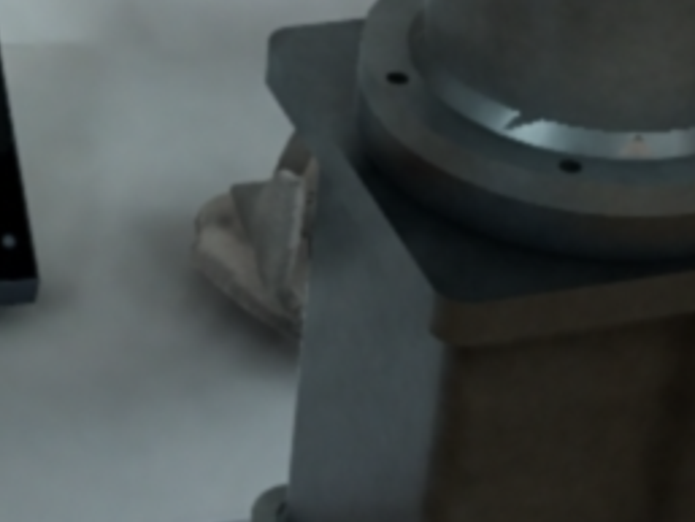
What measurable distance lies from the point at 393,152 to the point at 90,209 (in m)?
0.561

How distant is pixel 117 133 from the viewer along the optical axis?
1408mm

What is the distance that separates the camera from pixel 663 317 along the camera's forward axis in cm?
81.0

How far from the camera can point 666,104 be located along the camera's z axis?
782mm

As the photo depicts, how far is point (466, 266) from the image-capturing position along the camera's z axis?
77.8cm

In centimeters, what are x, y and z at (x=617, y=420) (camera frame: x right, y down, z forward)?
(7.7, 4.6, 82.7)

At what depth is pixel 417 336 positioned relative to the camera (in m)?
0.820

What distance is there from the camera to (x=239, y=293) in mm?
1268

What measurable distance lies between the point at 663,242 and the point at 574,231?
0.025 metres

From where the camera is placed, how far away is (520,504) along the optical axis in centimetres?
83.2

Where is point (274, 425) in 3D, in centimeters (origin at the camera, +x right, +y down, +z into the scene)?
(-3.1, 7.0, 122.7)

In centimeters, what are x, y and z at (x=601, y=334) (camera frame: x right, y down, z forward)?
(7.1, 2.0, 80.5)

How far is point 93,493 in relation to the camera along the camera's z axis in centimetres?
117.9

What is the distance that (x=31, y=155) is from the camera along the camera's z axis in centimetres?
138.5

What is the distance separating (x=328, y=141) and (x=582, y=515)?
132 mm
